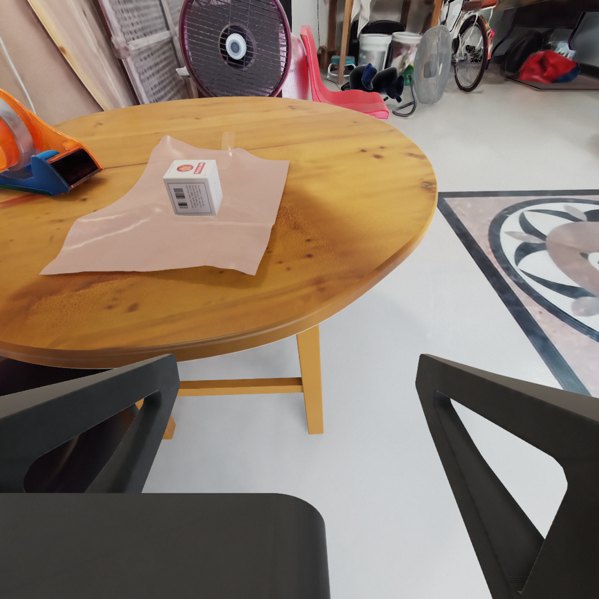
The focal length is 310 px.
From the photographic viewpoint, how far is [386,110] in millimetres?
1352

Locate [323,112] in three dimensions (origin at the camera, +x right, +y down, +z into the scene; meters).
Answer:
(0.047, -0.360, 0.588)

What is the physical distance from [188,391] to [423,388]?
55.7 centimetres

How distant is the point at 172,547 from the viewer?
2.9 cm

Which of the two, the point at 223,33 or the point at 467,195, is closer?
the point at 223,33

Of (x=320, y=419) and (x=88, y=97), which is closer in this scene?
(x=320, y=419)

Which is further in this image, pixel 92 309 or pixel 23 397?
pixel 92 309

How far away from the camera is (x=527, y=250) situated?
3.893ft

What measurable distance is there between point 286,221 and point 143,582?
1.039ft

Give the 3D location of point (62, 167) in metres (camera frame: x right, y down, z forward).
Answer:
(-0.268, -0.150, 0.347)

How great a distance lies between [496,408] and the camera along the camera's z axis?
0.071 meters

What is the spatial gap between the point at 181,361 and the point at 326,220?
0.200 m

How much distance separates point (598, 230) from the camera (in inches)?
50.24

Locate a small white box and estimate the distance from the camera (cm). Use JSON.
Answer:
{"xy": [199, 181], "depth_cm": 30.0}

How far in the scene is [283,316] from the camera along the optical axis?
23.4cm

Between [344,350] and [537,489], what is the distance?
50.2 cm

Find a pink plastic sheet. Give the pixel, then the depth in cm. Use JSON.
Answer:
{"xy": [154, 235], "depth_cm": 30.1}

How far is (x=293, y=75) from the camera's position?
1291 millimetres

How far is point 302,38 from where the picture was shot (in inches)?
45.57
